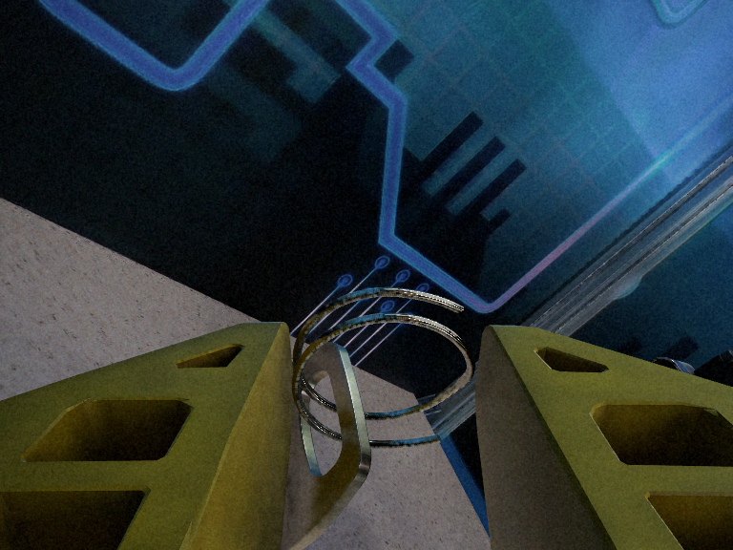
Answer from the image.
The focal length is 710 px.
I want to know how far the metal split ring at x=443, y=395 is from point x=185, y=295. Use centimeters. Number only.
58.1
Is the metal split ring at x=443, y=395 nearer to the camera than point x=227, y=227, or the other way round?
metal split ring at x=443, y=395
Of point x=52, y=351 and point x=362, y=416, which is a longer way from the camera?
point x=52, y=351
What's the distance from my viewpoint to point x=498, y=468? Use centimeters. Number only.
7.4
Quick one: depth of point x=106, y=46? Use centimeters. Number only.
49.5
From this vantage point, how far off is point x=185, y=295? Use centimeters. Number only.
64.1
